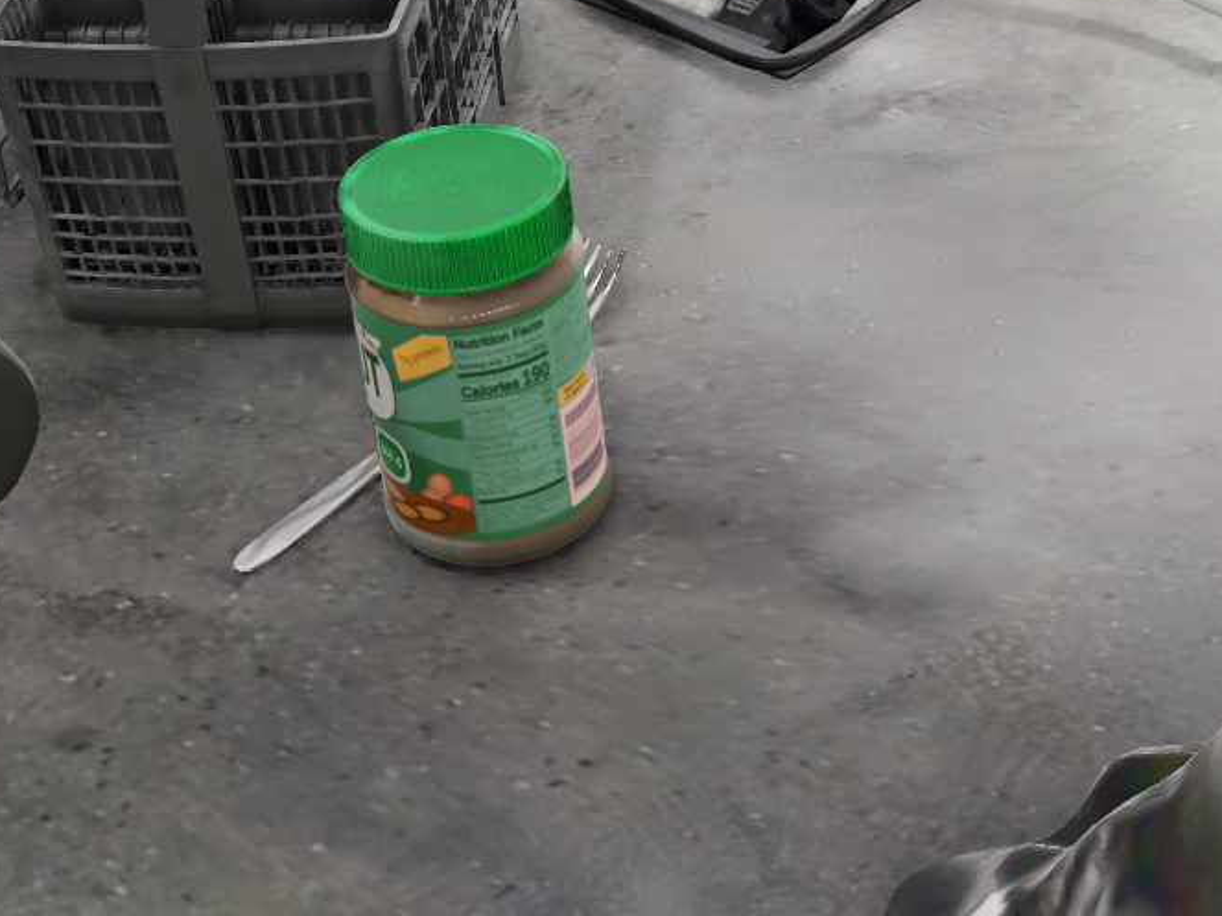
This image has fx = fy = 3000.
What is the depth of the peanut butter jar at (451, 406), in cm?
95.2
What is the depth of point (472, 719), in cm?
91.3
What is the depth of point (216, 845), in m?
0.874
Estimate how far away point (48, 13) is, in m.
1.095
